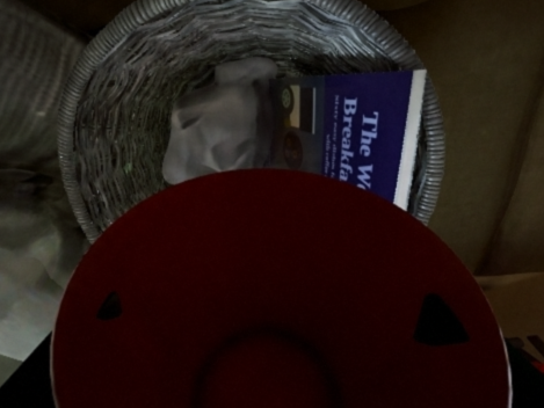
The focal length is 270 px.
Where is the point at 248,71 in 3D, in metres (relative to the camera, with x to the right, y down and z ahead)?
(-0.027, -0.145, 0.295)

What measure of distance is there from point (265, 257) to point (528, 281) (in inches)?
65.49

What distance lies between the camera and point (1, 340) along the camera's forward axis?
0.742 feet

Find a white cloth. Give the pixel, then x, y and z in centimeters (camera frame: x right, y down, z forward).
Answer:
(219, 135), at (-5.9, -7.6, 29.6)

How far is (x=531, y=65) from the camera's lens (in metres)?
0.405

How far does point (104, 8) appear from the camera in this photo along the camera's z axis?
12.85 inches

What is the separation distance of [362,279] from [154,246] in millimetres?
68

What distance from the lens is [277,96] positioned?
29.4cm

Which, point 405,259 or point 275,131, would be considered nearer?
point 405,259

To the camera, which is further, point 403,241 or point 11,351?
point 11,351

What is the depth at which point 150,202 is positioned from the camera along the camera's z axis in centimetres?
7.2

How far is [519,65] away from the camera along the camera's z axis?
0.403 m

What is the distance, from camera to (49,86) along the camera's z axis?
0.239 m

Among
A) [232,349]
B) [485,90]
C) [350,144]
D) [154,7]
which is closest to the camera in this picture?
[232,349]

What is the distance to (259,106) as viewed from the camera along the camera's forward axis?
1.018 ft

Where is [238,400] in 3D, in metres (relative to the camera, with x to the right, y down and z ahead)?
(-0.014, 0.082, 0.109)

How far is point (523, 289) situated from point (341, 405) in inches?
65.35

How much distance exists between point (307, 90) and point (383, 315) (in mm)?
205
